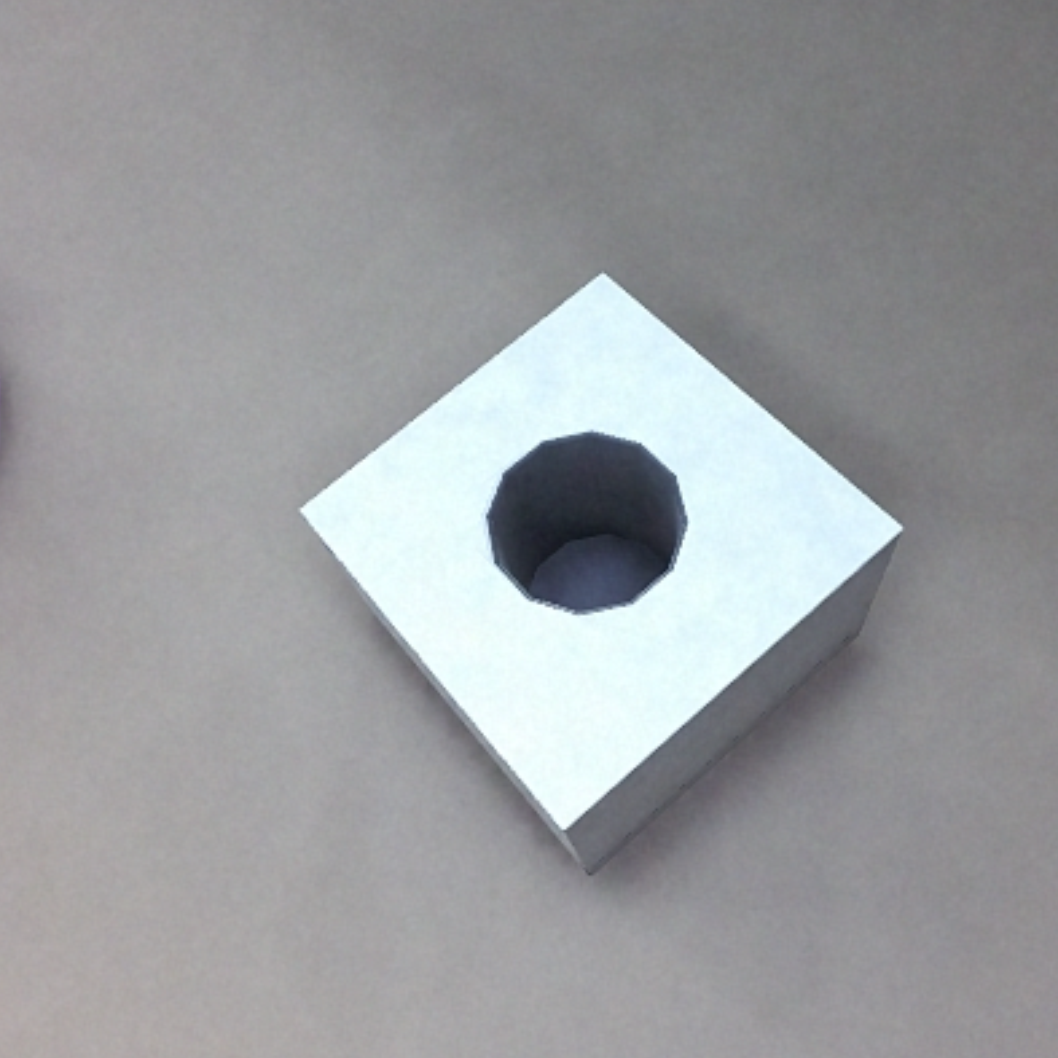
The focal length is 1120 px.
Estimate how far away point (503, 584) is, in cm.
13.9
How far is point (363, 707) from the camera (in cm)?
17.7
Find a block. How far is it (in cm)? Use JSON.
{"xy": [669, 618], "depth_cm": 13.3}
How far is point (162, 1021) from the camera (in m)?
0.161
